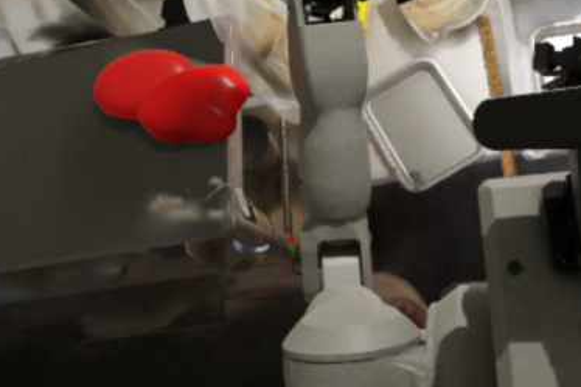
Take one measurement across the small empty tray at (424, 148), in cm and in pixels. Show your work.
True size ≈ 18.4 cm
Edge pixels: (380, 147), (462, 99)
Apparent size = sqrt((462 - 380)^2 + (147 - 99)^2) = 95 px
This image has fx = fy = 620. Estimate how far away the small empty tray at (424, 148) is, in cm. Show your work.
Depth = focal length * true size / apparent size = 620 * 18.4 / 95 = 120.1 cm
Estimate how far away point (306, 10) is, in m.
0.812
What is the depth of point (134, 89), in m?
0.992
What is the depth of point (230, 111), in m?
0.964
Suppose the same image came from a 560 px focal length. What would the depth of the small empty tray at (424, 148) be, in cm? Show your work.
Depth = focal length * true size / apparent size = 560 * 18.4 / 95 = 108.5 cm
